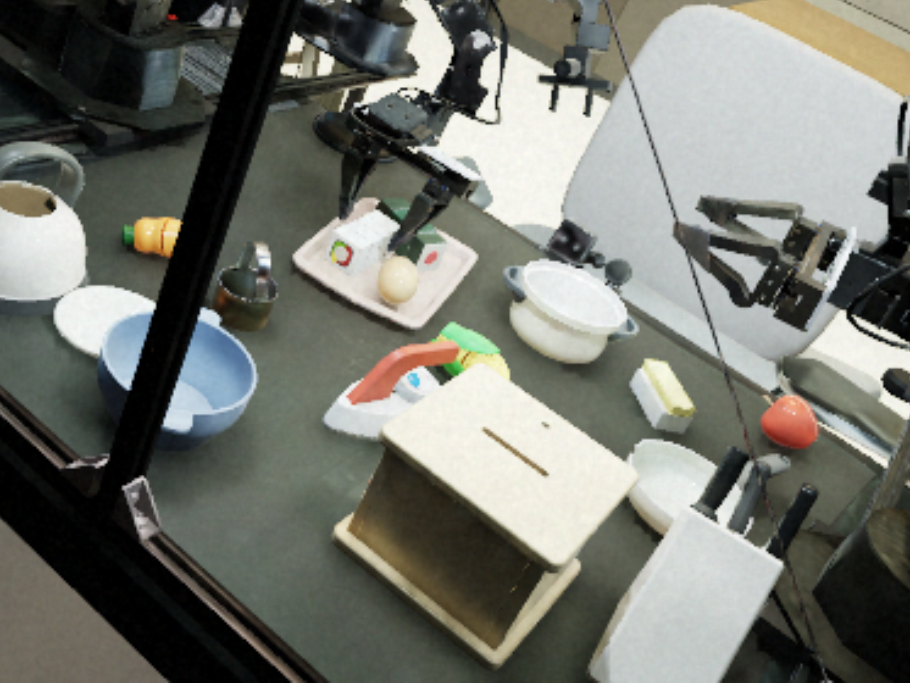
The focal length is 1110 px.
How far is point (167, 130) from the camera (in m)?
1.206
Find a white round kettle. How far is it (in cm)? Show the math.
Location: (18, 237)
Edges: (4, 146), (4, 314)
Apparent span = 314 − 146 = 168 px
Actual span ≈ 13.6 cm
Depth = focal length × actual span ÷ apparent span = 1110 × 13.6 ÷ 168 = 89.9 cm
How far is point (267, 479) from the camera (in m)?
0.845
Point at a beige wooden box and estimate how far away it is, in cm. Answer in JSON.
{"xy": [513, 489], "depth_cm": 75.7}
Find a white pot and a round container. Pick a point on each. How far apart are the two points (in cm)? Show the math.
White pot: at (584, 330), depth ≈ 111.3 cm
Round container: at (228, 286), depth ≈ 102.9 cm
Offset in the image plane ≈ 35.0 cm
Depth offset = 111.3 − 102.9 = 8.4 cm
Straight-line distance = √(offset in the image plane² + depth offset²) = √(35.0² + 8.4²) = 36.0 cm
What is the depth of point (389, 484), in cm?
77.8
